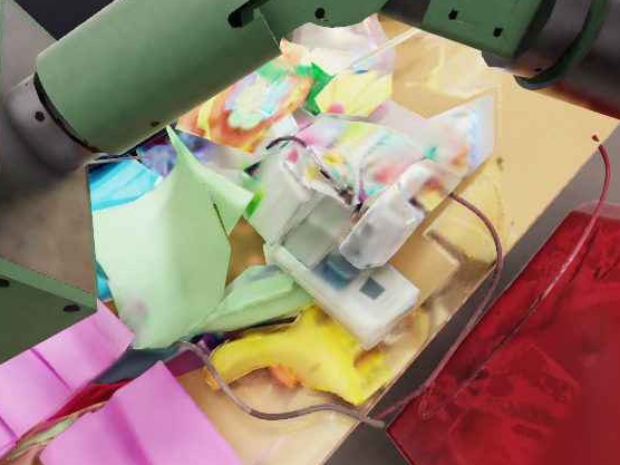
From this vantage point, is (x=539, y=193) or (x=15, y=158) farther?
(x=539, y=193)

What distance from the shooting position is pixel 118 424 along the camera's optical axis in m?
0.336

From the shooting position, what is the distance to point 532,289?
90.1 cm

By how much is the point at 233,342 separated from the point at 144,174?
209mm

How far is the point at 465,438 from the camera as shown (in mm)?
743

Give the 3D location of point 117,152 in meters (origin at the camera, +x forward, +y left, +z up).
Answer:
(0.180, 0.077, 0.030)

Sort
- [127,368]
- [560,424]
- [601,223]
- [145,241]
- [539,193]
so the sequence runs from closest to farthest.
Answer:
[127,368]
[145,241]
[539,193]
[560,424]
[601,223]

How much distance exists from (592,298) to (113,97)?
3.169 feet

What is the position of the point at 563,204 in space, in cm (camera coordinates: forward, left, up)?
(141.3, -81.4, 7.8)

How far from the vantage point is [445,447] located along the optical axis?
0.735 meters

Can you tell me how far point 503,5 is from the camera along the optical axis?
203mm

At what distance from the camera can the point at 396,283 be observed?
0.386 m

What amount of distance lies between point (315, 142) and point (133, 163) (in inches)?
7.80

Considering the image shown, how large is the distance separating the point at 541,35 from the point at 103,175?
0.411 metres

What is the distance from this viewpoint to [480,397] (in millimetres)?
784

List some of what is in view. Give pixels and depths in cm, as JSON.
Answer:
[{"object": "light green paper sheet", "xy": [187, 251], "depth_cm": 39.8}, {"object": "translucent grey packet", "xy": [417, 178], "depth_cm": 40.7}]

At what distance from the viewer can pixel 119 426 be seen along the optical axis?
1.098 feet

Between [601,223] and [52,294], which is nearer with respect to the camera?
[52,294]
